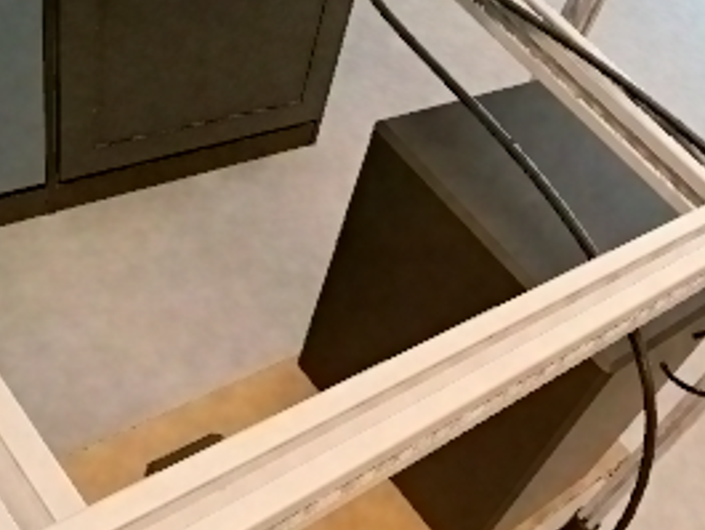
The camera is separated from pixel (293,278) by 1046mm.
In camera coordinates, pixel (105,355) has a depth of 914mm.
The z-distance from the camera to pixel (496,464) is 567mm.
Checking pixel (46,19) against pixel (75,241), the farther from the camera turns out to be pixel (75,241).
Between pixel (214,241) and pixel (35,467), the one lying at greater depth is pixel (214,241).
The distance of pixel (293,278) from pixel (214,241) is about 100mm.
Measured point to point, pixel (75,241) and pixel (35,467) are 845mm apart.
